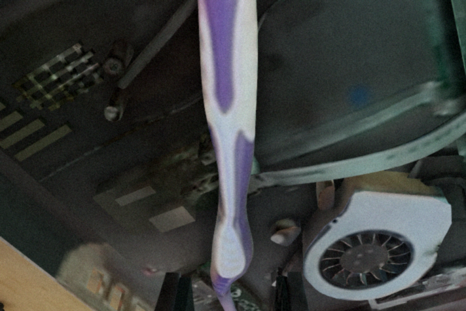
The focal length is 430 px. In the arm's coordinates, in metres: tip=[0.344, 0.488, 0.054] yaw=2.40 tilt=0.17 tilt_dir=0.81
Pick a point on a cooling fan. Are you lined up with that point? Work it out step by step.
Cooling fan: at (349, 247)
Spot straight below the gripper: (236, 247)
Offset right in the picture ≈ 0.039 m
Offset up in the picture ≈ -0.009 m
Picture right, in the arm's axes = (cos(yaw), sin(yaw)) = (cos(2.40), sin(2.40)) = (-0.737, 0.675)
Picture up, in the arm's axes = (-sin(yaw), cos(yaw)) = (-0.675, -0.737)
Move = offset right * picture right + offset up * picture up = 0.039 * (-0.737, 0.675) + (-0.009) * (-0.675, -0.737) = (-0.023, 0.033) m
Goal = tip + move = (0.344, 0.488) + (-0.023, 0.033) = (0.321, 0.521) m
Distance to move = sqrt((-0.023)^2 + 0.033^2) = 0.040 m
Lined up (within 0.02 m)? 0.040 >= 0.02, so no
